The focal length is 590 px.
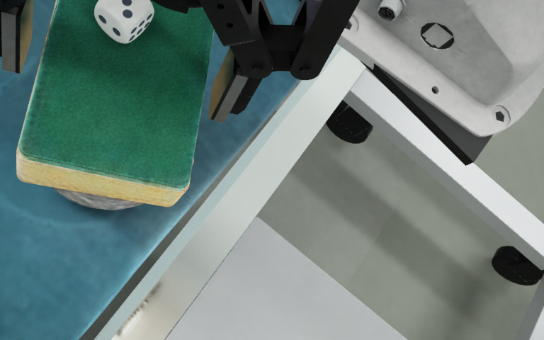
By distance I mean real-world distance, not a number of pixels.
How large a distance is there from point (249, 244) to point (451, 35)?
59.3cm

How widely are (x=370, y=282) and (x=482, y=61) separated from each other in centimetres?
84.0

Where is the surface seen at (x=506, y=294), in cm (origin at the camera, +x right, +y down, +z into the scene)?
(50.6, 26.8, 128.2)

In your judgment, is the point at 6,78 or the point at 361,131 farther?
the point at 361,131

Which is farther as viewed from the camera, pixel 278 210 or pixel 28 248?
pixel 278 210

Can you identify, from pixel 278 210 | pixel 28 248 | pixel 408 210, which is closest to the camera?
pixel 28 248

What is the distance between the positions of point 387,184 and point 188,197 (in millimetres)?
951

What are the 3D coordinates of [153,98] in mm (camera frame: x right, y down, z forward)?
(-50, -30, 248)

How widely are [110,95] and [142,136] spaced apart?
2.1 centimetres

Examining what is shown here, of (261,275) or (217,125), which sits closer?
(217,125)

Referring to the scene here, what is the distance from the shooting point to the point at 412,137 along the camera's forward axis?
1.10m

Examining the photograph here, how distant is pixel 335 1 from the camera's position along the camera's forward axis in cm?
20.4

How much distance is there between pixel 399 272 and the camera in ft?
3.96

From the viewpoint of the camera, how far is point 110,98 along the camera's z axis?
24.2 centimetres

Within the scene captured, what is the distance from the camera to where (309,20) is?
0.22 metres

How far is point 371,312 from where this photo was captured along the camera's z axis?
965 millimetres

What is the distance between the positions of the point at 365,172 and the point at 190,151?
102.6cm

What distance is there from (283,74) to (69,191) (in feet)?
0.53

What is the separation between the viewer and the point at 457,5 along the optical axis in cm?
36.8

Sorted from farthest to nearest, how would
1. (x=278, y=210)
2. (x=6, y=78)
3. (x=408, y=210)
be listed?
(x=408, y=210) > (x=278, y=210) > (x=6, y=78)

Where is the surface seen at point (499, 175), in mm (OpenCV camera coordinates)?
(524, 12, 1367)

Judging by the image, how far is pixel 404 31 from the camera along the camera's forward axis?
408 mm

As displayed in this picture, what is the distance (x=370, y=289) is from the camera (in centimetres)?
117.5
